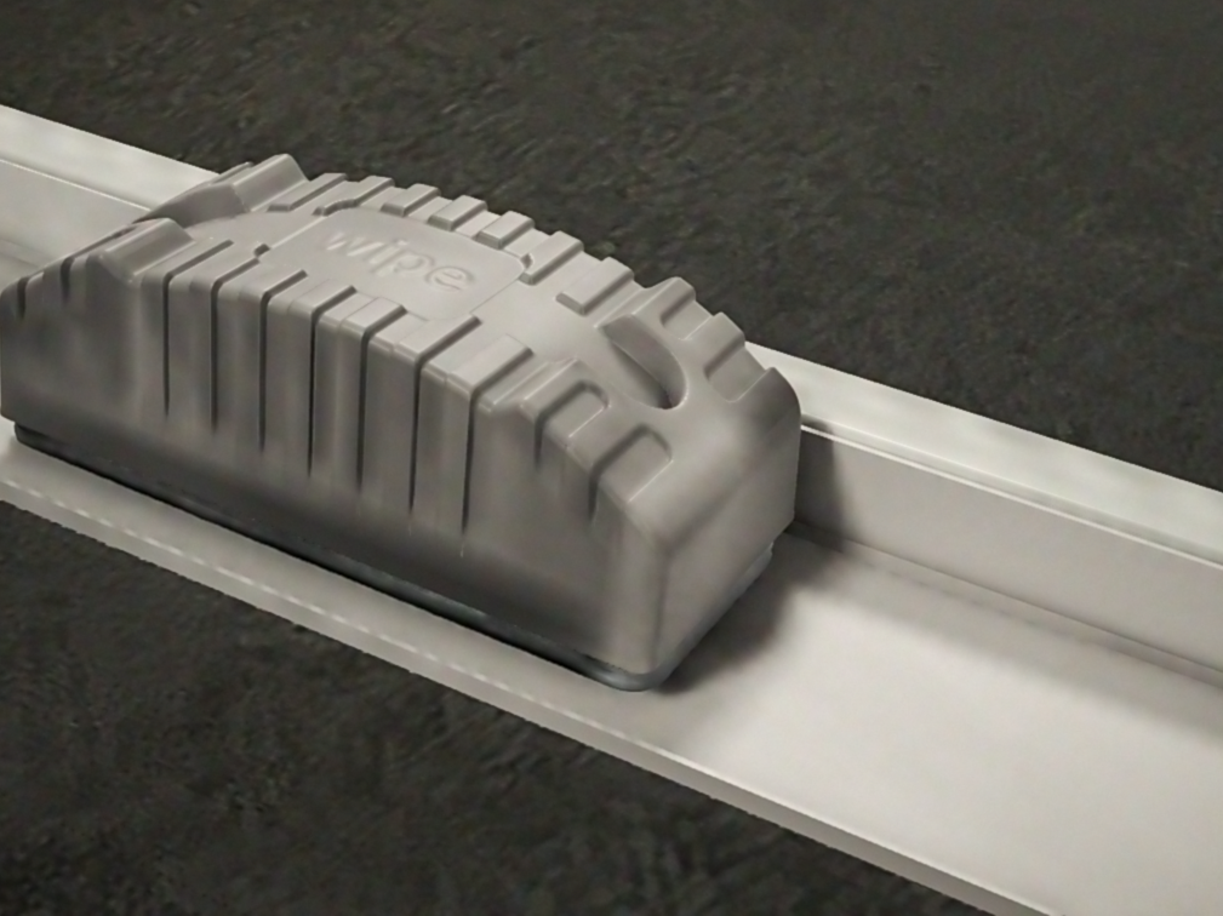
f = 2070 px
Q1. What's the real length of the grey ribbed block, longest dimension? No need to be exact. Use a full sentence.
A1. Measured end to end, the grey ribbed block is approximately 5 inches.

Q2. Can I get the width of the grey ribbed block? No need to be exact. Use a full sentence.
A2. The grey ribbed block has a width of 3 inches.

